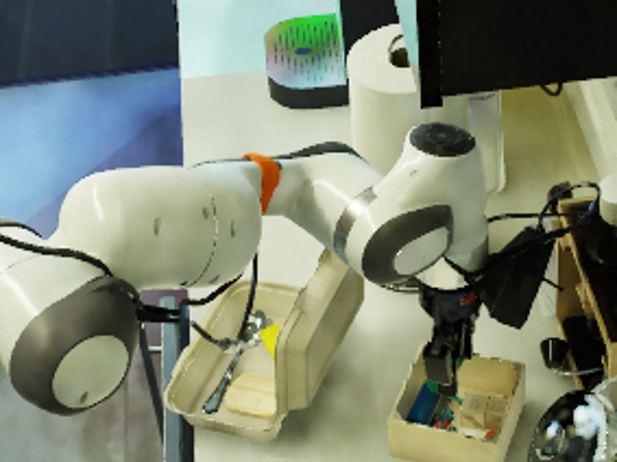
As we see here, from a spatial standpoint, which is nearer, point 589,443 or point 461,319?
point 589,443

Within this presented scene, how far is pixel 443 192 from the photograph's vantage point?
153.9 centimetres

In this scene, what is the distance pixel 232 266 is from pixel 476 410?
1.737ft

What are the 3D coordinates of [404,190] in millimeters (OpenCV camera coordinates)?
(95, -40, 1526)

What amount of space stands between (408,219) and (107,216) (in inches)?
13.56

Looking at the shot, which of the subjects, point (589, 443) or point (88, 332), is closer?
point (88, 332)

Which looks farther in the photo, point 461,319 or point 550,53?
point 461,319

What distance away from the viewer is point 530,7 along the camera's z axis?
1.260 m

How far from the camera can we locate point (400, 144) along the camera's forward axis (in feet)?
6.121

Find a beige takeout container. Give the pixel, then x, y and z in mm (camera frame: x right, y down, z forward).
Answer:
(332, 299), at (28, 79, 1766)

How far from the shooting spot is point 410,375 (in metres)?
1.820

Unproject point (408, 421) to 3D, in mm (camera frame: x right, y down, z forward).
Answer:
(118, 224, 1804)

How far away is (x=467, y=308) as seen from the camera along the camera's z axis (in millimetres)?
1667

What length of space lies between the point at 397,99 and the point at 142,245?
1.932ft

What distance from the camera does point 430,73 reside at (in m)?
1.292

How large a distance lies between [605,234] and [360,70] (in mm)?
356

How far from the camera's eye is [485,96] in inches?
80.49

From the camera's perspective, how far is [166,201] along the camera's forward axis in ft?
4.349
